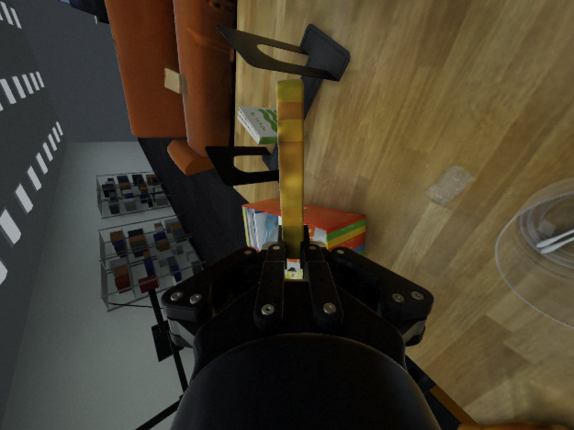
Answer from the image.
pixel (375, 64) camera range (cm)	27.4
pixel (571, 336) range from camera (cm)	19.3
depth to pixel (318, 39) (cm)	33.1
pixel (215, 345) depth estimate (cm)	7.7
